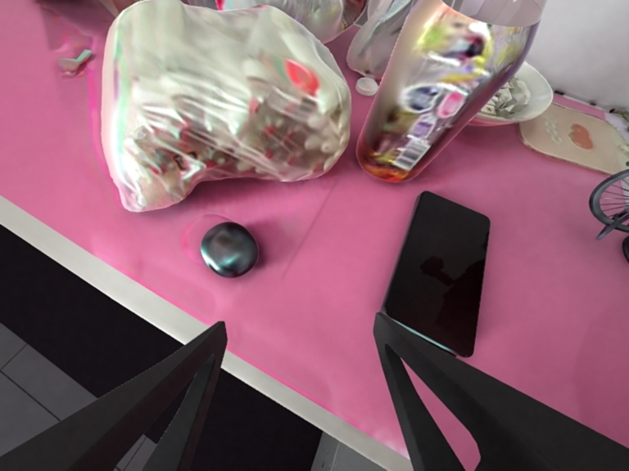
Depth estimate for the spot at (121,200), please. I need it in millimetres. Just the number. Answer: 214
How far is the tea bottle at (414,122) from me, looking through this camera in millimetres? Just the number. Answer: 171
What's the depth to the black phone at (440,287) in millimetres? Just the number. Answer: 184
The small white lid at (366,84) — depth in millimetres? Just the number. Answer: 322
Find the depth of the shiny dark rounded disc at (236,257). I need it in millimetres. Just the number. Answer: 179
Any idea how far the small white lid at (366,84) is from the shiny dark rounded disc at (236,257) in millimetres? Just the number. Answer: 341
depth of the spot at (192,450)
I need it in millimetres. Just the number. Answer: 73
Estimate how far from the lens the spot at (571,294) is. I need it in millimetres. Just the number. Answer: 209
